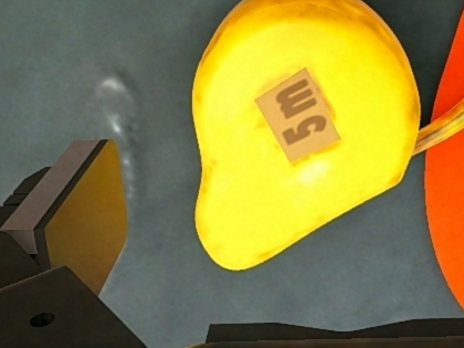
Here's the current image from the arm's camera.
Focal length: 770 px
fingertip line-up move for the spot at pixel x=4, y=180 (cm; positive means right and up): [-12.0, -5.8]
left/right shift for the yellow tape measure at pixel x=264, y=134 (cm; count right as positive): -2.3
measured depth of the yellow tape measure (cm): 23.4
forward distance from the jaw tips along the gripper's pointing direction to the spot at pixel x=4, y=180 (cm): 11.0
